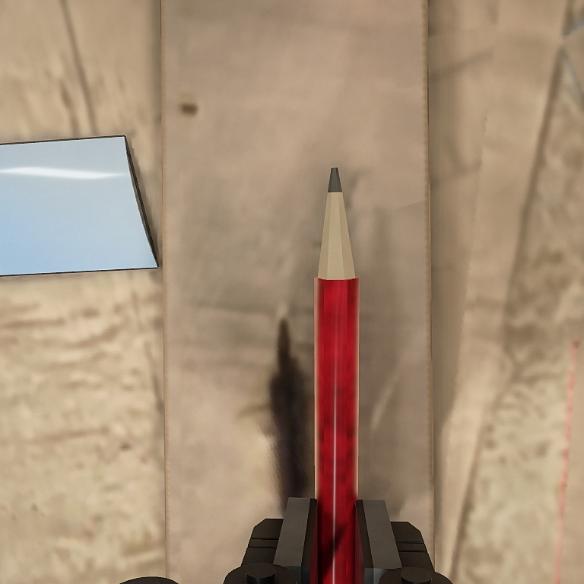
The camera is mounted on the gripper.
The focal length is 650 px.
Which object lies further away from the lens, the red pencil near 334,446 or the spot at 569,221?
The spot at 569,221.
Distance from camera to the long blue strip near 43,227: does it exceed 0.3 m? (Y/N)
N.
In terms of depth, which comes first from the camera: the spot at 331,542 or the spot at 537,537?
The spot at 331,542.
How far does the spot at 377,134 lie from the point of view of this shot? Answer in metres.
Approximately 0.152 m.
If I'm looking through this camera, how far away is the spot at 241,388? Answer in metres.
Approximately 0.164 m.
